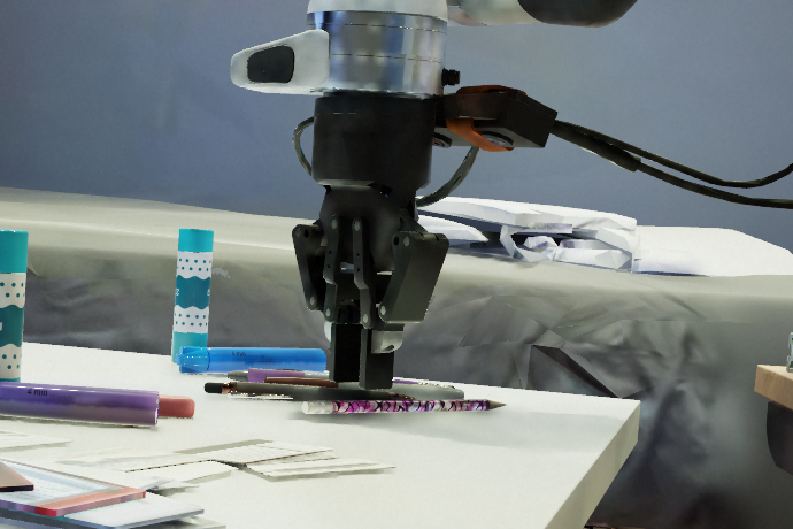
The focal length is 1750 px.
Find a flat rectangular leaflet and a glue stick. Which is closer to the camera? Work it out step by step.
Flat rectangular leaflet: at (59, 501), depth: about 68.0 cm
Glue stick: at (197, 296), depth: about 133.0 cm
Compare the depths: 68.0 < 133.0
Closer: flat rectangular leaflet
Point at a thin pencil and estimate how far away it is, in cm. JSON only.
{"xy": [440, 404], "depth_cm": 114.4}
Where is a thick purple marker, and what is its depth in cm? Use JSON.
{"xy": [98, 406], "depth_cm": 97.3}
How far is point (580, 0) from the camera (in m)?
1.049
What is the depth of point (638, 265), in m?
2.859
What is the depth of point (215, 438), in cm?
95.6
